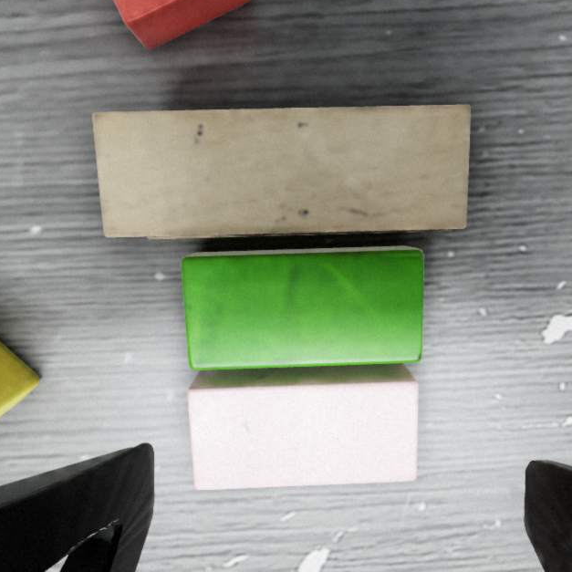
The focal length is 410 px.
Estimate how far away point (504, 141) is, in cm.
11.1
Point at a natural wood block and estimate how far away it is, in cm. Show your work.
Pixel: (427, 167)
Edges: (97, 174), (468, 167)
Apparent size = √((468 - 97)² + (174 - 167)²) = 371 px
True size ≈ 7.5 cm
Distance from the camera = focal length · true size / apparent size = 410 · 7.5 / 371 = 8.3 cm
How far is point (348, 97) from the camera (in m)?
0.11
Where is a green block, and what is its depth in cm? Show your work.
Pixel: (362, 290)
Edges: (184, 311), (423, 304)
Apparent size = √((423 - 184)² + (311 - 304)²) = 239 px
True size ≈ 6.0 cm
Distance from the camera = focal length · true size / apparent size = 410 · 6.0 / 239 = 10.3 cm
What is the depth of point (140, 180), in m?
0.08
